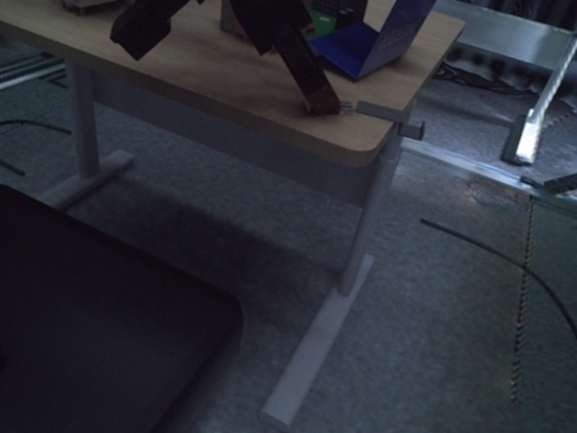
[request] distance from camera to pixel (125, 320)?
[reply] 28.3 in from the camera.
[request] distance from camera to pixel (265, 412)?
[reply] 33.2 in from the camera.
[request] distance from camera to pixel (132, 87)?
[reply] 44.0 in from the camera.
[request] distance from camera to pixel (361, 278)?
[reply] 44.8 in from the camera.
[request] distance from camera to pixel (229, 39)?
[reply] 24.9 in from the camera.
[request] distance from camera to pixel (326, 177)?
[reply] 40.0 in from the camera.
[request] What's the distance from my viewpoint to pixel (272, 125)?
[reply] 18.8 in.
